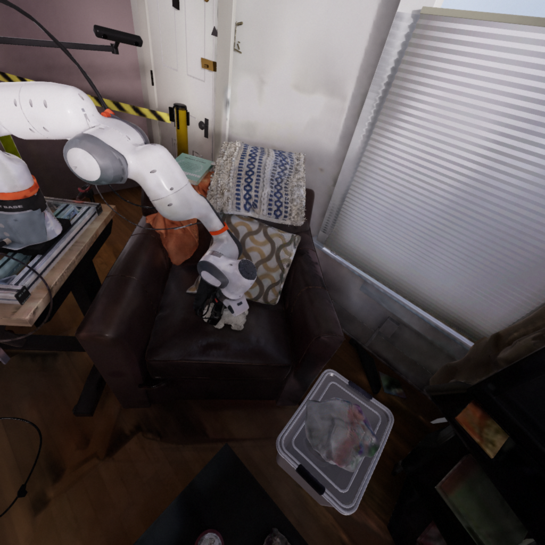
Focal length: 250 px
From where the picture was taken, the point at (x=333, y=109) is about forty-eight inches away.
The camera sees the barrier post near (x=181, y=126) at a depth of fifty-four inches.
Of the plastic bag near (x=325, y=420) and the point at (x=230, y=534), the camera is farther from the plastic bag near (x=325, y=420).
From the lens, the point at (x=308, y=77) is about forty-nine inches away.
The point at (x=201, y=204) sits twenty-eight inches from the camera.
